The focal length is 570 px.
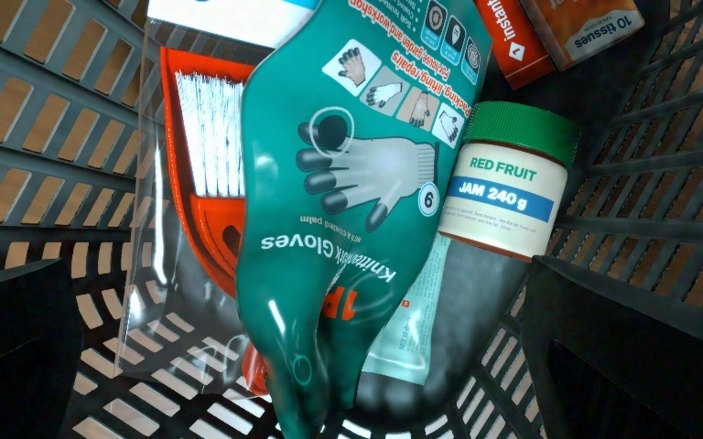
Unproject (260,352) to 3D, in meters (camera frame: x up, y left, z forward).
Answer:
(-0.067, 0.046, 0.288)

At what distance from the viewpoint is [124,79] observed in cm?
28.0

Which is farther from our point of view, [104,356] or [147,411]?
[104,356]

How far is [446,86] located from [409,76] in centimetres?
3.1

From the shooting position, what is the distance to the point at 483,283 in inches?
15.28

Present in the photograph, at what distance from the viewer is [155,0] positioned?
0.248 meters

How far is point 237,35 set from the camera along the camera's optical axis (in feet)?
0.909

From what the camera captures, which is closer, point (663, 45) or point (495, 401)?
point (495, 401)

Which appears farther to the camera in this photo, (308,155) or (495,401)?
(495,401)

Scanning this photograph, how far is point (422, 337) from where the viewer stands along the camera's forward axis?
0.366 m

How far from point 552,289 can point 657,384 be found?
26mm

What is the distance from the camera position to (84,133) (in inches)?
17.56

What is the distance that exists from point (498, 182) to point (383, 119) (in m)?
0.074

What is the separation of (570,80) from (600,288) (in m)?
0.350

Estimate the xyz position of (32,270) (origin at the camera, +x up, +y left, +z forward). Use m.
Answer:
(-0.007, 0.046, 0.083)

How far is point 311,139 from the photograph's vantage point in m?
0.288

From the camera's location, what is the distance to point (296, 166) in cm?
28.3
